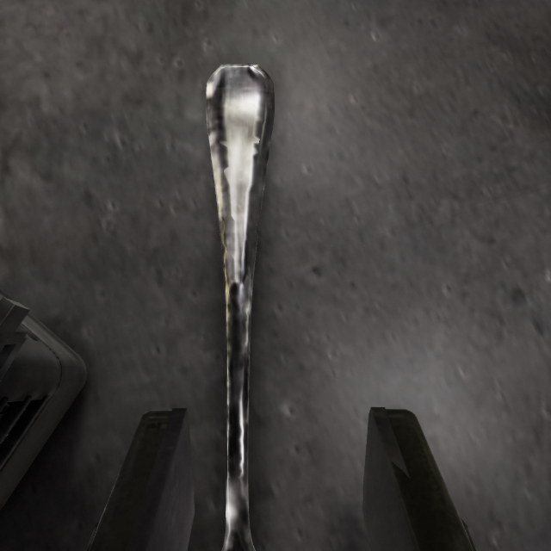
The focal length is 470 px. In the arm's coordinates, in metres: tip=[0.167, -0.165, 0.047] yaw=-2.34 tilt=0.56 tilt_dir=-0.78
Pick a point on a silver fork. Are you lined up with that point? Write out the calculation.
Silver fork: pixel (252, 99)
Going straight down, the gripper lands at: (276, 423)
Error right in the image ≈ -0.006 m
Error up in the image ≈ 0.091 m
Image right, in the arm's axes = (cos(yaw), sin(yaw)) = (cos(-2.34), sin(-2.34)) = (-0.696, -0.718)
Image up, in the arm's axes = (-sin(yaw), cos(yaw)) = (0.718, -0.696)
Move = error right * image right + error up * image up = -0.006 * (-0.696, -0.718) + 0.091 * (0.718, -0.696) = (0.070, -0.059) m
New position = tip + move = (0.167, -0.165) + (0.070, -0.059) = (0.237, -0.224) m
Distance to move = sqrt(0.070^2 + (-0.059)^2) = 0.092 m
Lined up (within 0.02 m)? 0.092 >= 0.02, so no
